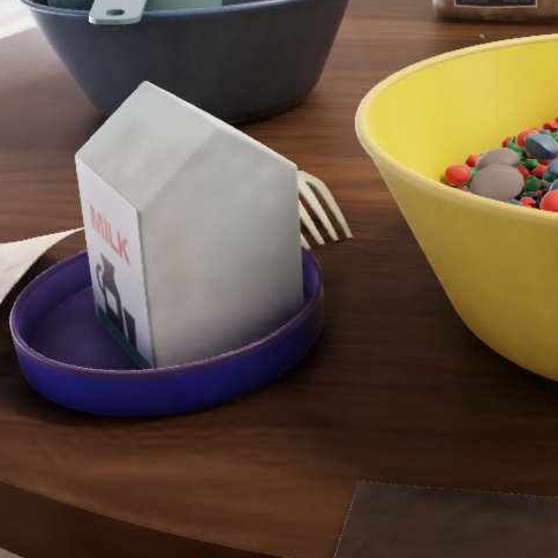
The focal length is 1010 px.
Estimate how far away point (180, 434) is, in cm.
26.7
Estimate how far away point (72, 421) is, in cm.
27.4
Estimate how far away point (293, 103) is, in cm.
52.0
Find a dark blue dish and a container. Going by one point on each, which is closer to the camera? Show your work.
Dark blue dish: pixel (68, 331), depth ≈ 31.5 cm
Container: pixel (223, 233), depth ≈ 28.0 cm
Depths: 28.0 < 31.5
Closer: container
